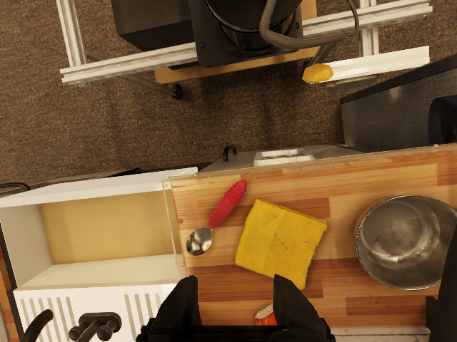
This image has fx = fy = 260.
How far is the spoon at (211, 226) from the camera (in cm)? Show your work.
Real size ~ 13.4 cm
Edge pixels: (189, 253), (247, 184)
Size in the image = sqrt((247 - 189)**2 + (253 - 184)**2) = 90 px
Distance = focal length * real size / size in the image = 260 * 13.4 / 90 = 38.7 cm
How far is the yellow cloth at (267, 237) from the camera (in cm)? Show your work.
Real size ~ 10.1 cm
Edge pixels: (243, 228), (312, 255)
Size in the image = sqrt((312 - 243)**2 + (255 - 228)**2) = 74 px
Distance = focal length * real size / size in the image = 260 * 10.1 / 74 = 35.5 cm
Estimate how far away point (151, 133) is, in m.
0.926
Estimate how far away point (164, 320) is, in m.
0.127
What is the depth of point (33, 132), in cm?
99.2
